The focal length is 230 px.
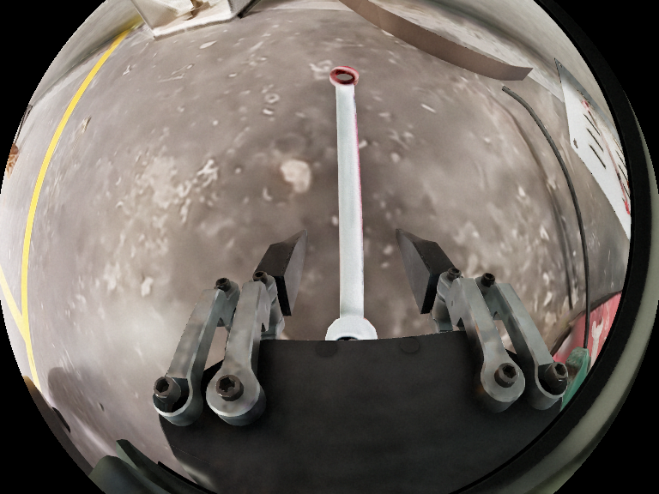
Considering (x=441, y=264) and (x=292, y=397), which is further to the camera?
(x=441, y=264)

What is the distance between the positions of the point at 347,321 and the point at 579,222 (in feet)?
0.73

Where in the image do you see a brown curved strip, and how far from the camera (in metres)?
(479, 67), 0.147 metres

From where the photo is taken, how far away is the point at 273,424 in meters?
0.03

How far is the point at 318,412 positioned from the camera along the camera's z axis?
0.04m

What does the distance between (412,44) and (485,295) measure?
24.4 cm

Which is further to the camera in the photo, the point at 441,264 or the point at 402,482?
the point at 441,264

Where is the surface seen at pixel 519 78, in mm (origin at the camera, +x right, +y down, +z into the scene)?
(229, -204, 154)

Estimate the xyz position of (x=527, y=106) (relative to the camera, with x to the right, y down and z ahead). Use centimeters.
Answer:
(17.0, -12.1, 11.8)

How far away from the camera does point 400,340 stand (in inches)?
1.99

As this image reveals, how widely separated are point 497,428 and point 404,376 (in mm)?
24

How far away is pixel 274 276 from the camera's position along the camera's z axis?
82 mm

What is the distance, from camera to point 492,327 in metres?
0.04

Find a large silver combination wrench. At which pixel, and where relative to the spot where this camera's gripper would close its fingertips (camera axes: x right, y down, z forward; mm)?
[353, 206], offset (1, -16, -2)

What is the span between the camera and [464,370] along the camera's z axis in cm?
4.0

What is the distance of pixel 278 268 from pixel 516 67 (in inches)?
11.85

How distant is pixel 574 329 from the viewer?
0.411 ft

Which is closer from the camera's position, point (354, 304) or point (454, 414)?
point (454, 414)

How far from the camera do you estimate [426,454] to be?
0.083 ft
